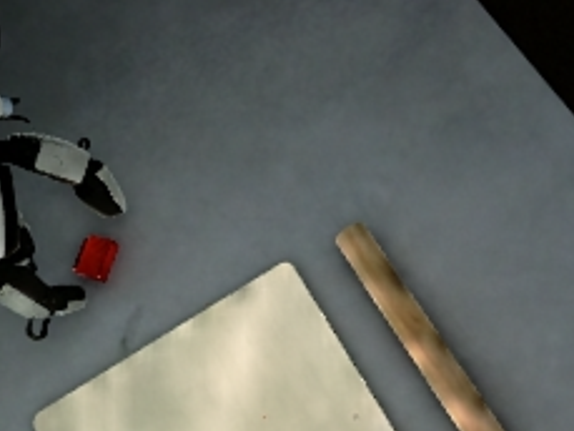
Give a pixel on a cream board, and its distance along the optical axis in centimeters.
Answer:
(131, 412), 63.4 centimeters

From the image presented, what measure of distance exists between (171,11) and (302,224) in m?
0.247

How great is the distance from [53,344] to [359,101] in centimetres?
31.5

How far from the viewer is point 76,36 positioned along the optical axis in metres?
0.772

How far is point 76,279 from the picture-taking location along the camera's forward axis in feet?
2.258

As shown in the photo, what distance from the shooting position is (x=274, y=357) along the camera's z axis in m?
0.628

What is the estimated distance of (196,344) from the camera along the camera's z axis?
25.32 inches

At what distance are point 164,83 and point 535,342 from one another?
38.9 cm

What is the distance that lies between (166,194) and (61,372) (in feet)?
0.527

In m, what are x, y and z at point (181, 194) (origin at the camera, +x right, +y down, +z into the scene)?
(-0.085, -0.019, 0.698)

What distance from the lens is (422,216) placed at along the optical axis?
65.4 cm

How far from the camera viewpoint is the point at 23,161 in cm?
59.3

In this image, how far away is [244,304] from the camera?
647 mm

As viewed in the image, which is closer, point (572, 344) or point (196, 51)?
point (572, 344)

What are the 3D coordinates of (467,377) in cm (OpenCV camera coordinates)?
(13.3, 11.9, 58.9)

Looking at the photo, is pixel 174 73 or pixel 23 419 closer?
pixel 23 419

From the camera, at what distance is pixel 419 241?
25.48 inches

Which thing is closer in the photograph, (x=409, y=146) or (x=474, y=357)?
(x=474, y=357)
